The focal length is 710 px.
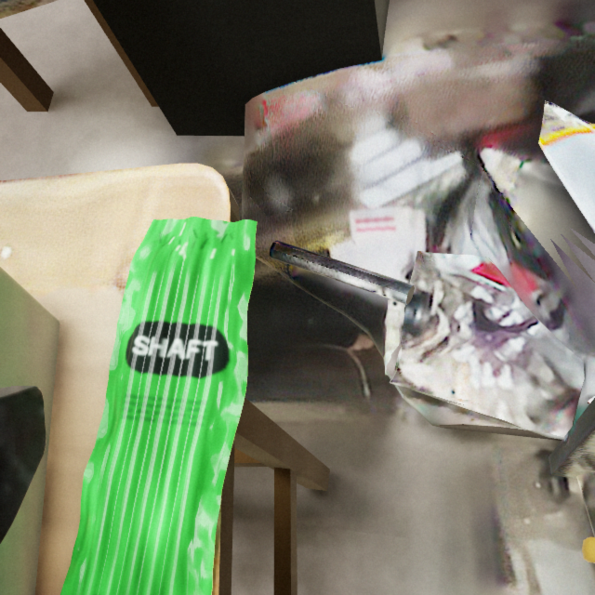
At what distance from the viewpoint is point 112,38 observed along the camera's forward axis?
112.1 cm

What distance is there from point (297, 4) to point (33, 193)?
0.647 meters

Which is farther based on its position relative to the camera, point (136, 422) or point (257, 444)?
point (257, 444)

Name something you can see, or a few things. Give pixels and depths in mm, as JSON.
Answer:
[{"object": "crumpled silvery plastic bag", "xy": [491, 326], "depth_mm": 867}]

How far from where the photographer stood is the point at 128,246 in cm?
34.4

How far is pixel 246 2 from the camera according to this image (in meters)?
0.919

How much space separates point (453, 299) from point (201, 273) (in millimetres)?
628

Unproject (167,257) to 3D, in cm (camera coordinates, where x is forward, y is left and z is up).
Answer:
(33.1, 6.1, 1.9)

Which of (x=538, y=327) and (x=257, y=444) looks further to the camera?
(x=538, y=327)

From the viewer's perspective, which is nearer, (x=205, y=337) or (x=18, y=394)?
(x=18, y=394)

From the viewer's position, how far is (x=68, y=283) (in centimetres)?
34.3

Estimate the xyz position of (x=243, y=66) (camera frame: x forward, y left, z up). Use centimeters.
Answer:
(104.6, 8.0, 34.1)

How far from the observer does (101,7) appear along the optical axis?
968mm

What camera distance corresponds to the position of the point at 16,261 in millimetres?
353

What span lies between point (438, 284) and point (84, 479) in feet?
2.249

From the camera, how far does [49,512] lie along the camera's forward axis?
0.304 metres

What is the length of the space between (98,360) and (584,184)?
0.644m

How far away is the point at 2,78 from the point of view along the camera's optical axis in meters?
1.248
